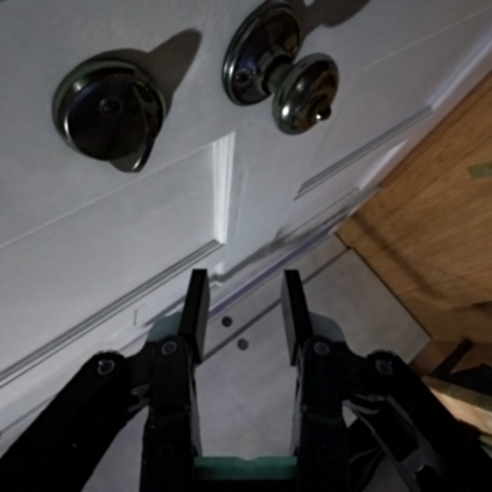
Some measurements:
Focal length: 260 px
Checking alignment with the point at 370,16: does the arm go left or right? right
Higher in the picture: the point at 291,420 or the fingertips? the fingertips
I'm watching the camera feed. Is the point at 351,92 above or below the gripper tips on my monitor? above
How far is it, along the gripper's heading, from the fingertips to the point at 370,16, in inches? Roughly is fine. 8 in
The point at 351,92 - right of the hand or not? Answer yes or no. yes
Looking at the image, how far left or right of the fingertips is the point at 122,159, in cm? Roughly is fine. left 7 cm
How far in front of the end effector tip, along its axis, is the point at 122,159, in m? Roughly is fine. 0.06 m
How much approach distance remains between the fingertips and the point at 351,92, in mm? 318 mm
